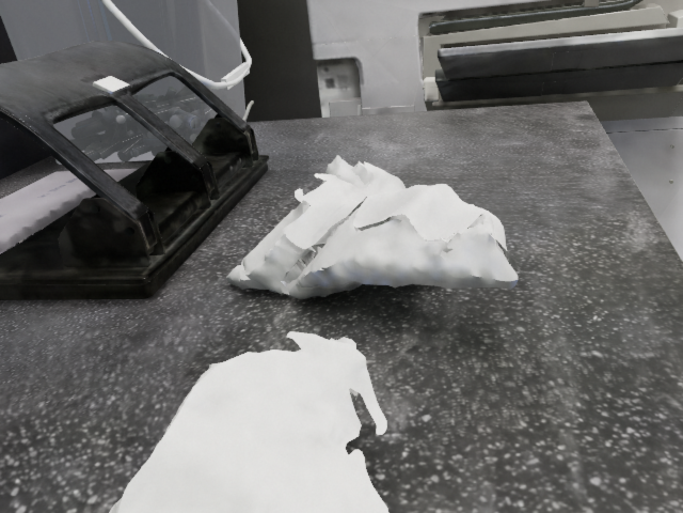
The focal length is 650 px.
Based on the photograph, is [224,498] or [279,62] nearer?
[224,498]

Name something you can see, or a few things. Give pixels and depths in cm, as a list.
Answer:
- black hole punch (184, 199): 48.0 cm
- crumpled white paper (332, 243): 34.5 cm

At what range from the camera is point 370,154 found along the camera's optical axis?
644mm

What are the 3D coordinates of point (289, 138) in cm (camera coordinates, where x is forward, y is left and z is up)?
(74.1, 5.9, 13.4)

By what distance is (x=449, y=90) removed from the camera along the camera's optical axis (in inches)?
36.24

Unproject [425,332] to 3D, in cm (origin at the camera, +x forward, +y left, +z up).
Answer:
(33.0, -4.2, -3.9)

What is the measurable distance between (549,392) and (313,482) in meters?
0.13

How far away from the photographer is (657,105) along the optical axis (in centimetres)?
95.1

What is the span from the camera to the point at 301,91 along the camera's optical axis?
5.931 ft

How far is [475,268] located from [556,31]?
863 mm

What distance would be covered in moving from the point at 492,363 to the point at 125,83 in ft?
1.15

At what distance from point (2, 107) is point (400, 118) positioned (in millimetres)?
480

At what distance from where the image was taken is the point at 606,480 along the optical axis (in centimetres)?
22.9

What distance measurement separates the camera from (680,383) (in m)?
0.27

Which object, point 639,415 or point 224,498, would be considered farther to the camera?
point 639,415

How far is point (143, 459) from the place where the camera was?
26.6 cm

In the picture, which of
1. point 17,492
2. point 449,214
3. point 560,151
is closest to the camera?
point 17,492

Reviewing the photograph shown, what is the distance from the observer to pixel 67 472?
0.862ft
